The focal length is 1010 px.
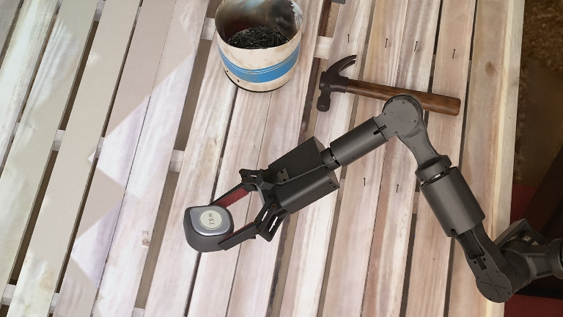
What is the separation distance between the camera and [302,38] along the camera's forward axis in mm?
2114

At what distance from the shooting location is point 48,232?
1900 millimetres

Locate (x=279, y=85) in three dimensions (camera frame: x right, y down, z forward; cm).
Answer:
(-0.4, -14.8, 204.2)

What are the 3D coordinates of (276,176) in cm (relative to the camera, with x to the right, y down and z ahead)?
(-0.8, 2.9, 164.8)

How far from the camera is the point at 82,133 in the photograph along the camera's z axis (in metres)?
1.998

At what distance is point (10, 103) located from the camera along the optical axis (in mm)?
2025

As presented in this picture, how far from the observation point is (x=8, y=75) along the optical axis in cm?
205.3

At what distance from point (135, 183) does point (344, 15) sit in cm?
57.9

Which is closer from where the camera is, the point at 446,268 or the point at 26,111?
the point at 446,268

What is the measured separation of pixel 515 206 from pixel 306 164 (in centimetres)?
135.9

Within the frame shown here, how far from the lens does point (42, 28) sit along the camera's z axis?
83.00 inches

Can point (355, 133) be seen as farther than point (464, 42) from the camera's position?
No

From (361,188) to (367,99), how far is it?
201 millimetres

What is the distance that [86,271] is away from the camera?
1.865 metres

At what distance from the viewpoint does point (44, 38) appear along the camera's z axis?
2.097m

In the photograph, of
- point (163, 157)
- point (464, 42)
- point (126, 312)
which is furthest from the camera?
point (464, 42)

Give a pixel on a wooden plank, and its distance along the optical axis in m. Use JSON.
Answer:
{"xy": [137, 219], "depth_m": 1.919}

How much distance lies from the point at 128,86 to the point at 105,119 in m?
0.086
